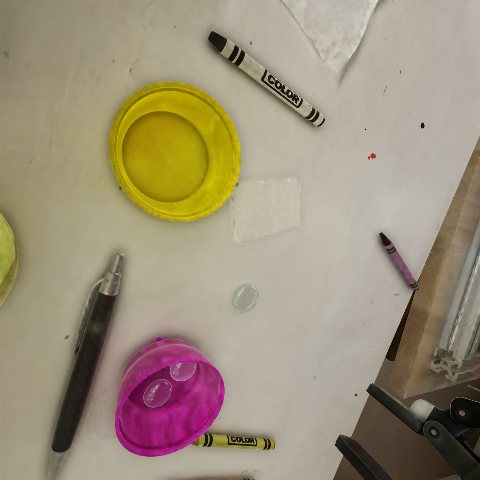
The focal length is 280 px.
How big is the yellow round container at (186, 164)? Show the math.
True span ≈ 5.9 cm
Edge pixels: (125, 101), (225, 201)
Apparent span = √((225 - 125)² + (201 - 101)²) = 141 px
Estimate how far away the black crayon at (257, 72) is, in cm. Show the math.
True span ≈ 8.7 cm
Edge pixels: (209, 34), (322, 124)
Apparent span = √((322 - 209)² + (124 - 34)²) = 144 px
Depth = focal length · true span / apparent span = 280 · 8.7 / 144 = 16.9 cm
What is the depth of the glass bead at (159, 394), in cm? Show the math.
True span ≈ 1.5 cm
Edge pixels: (149, 385), (166, 401)
Apparent span = √((166 - 149)² + (401 - 385)²) = 23 px
Depth = focal length · true span / apparent span = 280 · 1.5 / 23 = 18.3 cm
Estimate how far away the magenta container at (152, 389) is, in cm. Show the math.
True span ≈ 6.0 cm
Edge pixels: (127, 364), (199, 436)
Apparent span = √((199 - 127)² + (436 - 364)²) = 102 px
Depth = focal length · true span / apparent span = 280 · 6.0 / 102 = 16.5 cm
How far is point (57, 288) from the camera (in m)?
0.143
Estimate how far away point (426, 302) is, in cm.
41.9
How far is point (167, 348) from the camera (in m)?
0.157
